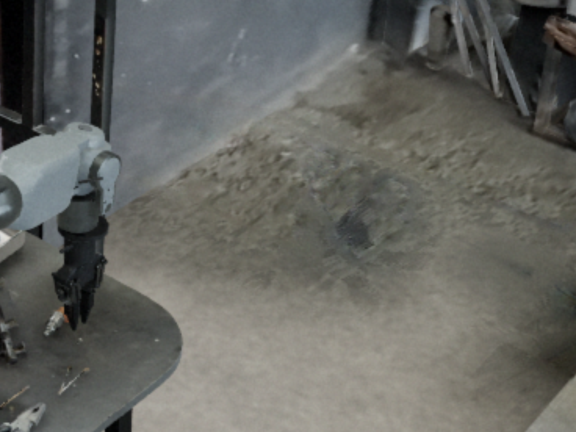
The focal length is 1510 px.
| camera-to-black handled pliers at 24,420 distance | 7.2 feet |
| the fuel rail at 7,346 distance from viewpoint | 7.6 feet |
| the point at 119,302 observed depth | 8.1 feet |
| estimated 3D distance, the black handled pliers at 24,420 to the fuel rail at 7,346 | 0.5 feet |
| estimated 3D distance, the point at 102,185 to the point at 41,174 | 0.6 feet |
| the point at 41,174 depth | 6.5 feet |
| distance the point at 74,337 to the point at 113,326 | 0.2 feet |
| the point at 66,202 z-depth | 6.8 feet |
